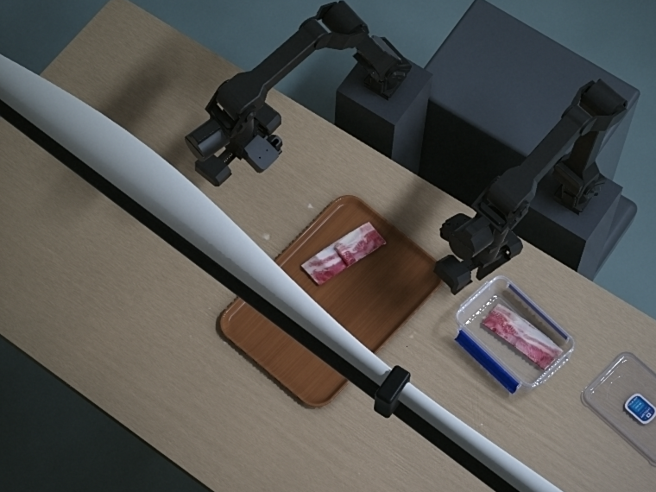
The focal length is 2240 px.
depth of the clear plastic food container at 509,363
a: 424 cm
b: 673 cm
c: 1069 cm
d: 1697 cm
a

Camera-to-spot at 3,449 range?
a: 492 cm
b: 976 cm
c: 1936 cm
a

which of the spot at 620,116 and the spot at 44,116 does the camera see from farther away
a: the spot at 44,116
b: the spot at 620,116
b

